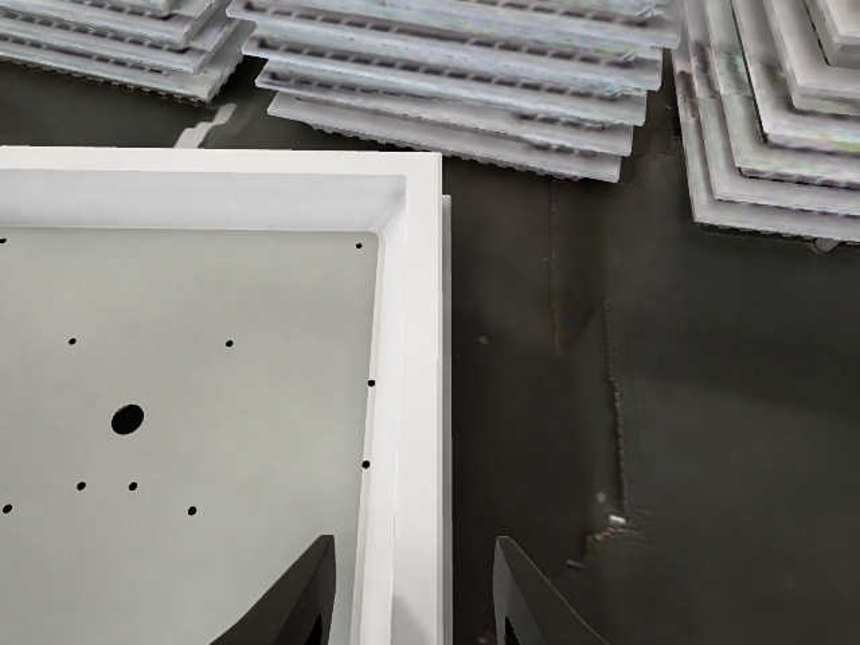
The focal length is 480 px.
From the hand camera's perspective, the spot at pixel 225,219 is offset from the gripper centerline by 2.4 in up.
For the fingertips to be even with the spot at pixel 298,219, the arm must advance 4.2 in.
Compared with the fingertips, the spot at pixel 298,219 sits off to the side by 1.8 in to the left.
From the fingertips, the distance to the spot at pixel 112,527 comes to 3.7 in.
The sideways correction needed to align the end effector with the spot at pixel 225,219 is 3.0 in to the left.
Projected onto the approach axis, the distance from the fingertips to the spot at pixel 225,219 comes to 4.2 in.
